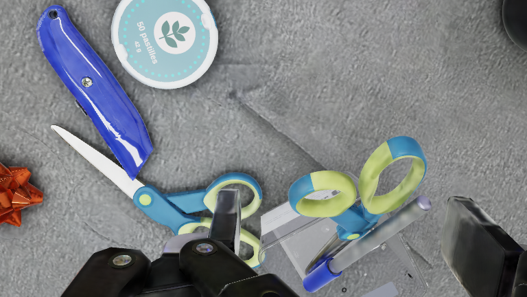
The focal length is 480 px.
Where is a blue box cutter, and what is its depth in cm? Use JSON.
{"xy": [117, 117], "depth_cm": 37.8}
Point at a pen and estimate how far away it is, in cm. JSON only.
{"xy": [348, 257], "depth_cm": 37.5}
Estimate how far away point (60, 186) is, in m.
0.41
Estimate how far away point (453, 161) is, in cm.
42.4
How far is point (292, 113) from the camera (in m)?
0.40
